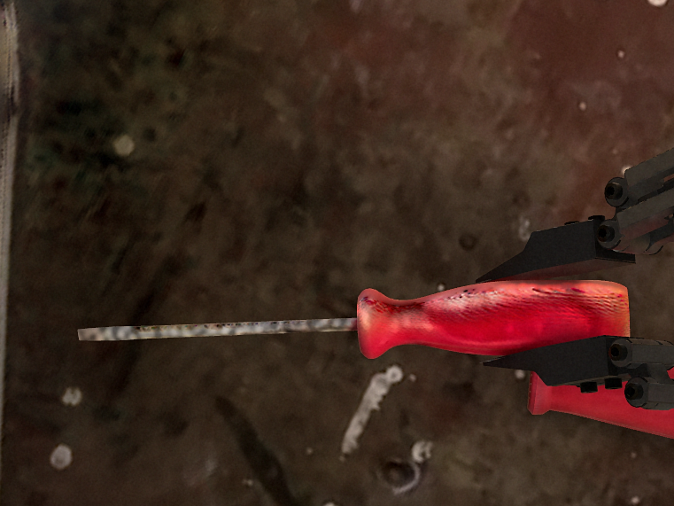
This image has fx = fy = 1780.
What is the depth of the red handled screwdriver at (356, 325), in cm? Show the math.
Physical size ≈ 17.6 cm
Edges: (108, 340), (628, 310)
Apparent size = √((628 - 108)² + (340 - 310)²) = 521 px
Depth = focal length · physical size / apparent size = 1780 · 17.6 / 521 = 60.1 cm
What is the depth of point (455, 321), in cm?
58.5
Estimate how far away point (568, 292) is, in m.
0.581
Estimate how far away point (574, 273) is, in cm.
58.5
